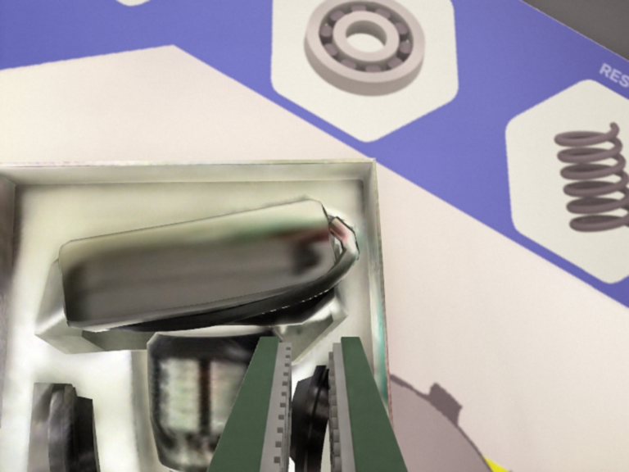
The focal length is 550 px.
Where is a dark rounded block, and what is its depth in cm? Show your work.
Pixel: (119, 283)
Edges: (63, 303), (359, 252)
Size in pixels = √((359 - 63)² + (303 - 252)²) = 300 px
Real size ≈ 7.6 cm
Depth = focal length · real size / size in pixels = 550 · 7.6 / 300 = 13.9 cm
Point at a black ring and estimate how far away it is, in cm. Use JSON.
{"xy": [79, 420], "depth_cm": 13.2}
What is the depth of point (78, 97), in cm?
19.8
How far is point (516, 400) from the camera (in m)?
0.189
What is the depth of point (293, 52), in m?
0.209
